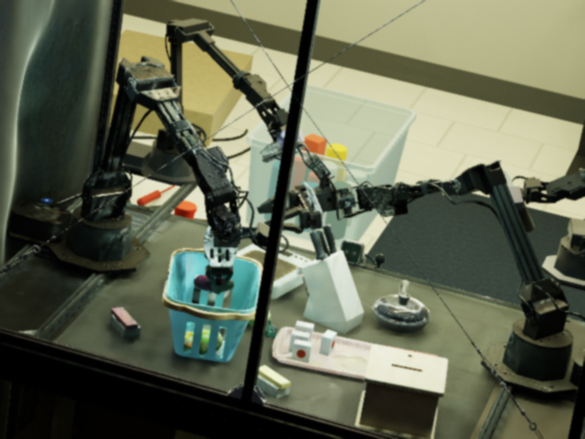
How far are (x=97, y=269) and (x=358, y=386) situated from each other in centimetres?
61.5

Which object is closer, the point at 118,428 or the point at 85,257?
the point at 85,257

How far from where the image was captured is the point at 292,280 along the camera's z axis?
4199 millimetres

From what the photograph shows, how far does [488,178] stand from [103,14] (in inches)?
36.19

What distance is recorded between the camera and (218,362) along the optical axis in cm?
387.7

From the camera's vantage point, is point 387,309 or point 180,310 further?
point 387,309

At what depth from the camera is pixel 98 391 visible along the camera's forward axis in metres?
3.820

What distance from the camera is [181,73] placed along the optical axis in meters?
4.588

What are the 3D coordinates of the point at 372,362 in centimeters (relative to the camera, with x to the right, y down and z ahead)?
(14.8, 26.5, 372.9)

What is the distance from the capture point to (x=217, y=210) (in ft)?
12.635

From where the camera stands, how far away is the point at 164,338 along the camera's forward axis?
3.933m

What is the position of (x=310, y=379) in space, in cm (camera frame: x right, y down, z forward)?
(3.4, 30.7, 387.3)

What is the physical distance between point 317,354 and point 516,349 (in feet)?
1.284

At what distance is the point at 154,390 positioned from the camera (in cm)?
375.2

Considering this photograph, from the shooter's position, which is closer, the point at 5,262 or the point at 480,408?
the point at 480,408

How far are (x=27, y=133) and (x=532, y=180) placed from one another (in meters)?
1.098

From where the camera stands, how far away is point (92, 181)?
13.480 feet
